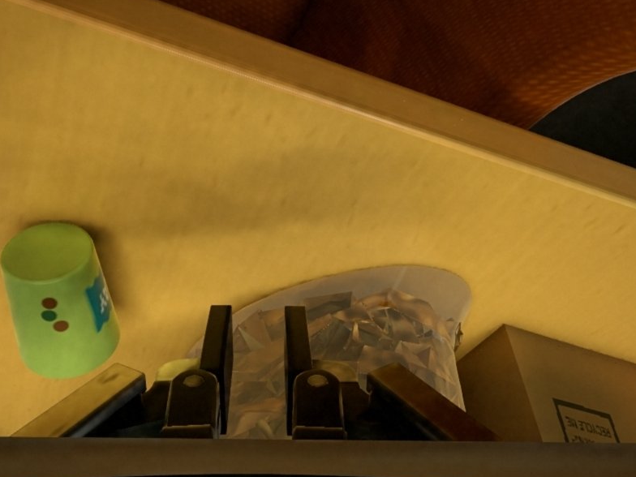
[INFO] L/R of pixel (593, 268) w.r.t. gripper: Right.
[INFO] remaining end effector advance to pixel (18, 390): 13 centimetres.
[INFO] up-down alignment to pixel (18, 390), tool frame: 12 centimetres down.
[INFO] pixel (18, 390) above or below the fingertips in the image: Below.
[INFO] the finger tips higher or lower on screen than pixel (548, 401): Higher.
